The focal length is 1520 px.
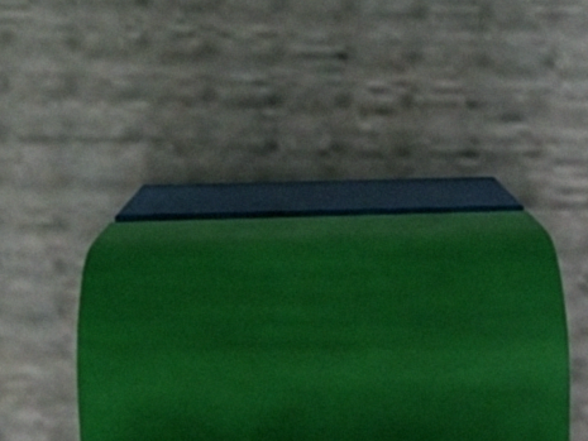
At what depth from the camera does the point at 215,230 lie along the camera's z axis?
0.710ft

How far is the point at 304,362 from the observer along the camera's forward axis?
19.3 centimetres

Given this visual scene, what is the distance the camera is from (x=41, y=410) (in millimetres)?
277

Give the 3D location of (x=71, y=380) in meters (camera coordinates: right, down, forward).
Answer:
(-0.040, 0.029, 0.276)

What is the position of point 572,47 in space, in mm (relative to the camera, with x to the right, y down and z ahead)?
(49, -30, 266)

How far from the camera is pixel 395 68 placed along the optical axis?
0.876 feet

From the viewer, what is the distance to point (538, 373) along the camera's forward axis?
0.192 meters

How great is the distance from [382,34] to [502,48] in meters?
0.021

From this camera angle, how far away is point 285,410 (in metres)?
0.193

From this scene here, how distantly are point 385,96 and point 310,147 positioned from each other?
0.052ft

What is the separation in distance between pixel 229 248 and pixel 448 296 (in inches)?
1.20

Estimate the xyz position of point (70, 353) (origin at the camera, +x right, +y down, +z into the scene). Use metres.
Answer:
(-0.040, 0.024, 0.275)

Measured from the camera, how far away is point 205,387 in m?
0.193

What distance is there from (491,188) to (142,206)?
5.8 centimetres

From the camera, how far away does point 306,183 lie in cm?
26.6

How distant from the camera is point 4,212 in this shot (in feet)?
0.891

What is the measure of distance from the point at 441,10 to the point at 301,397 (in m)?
0.096
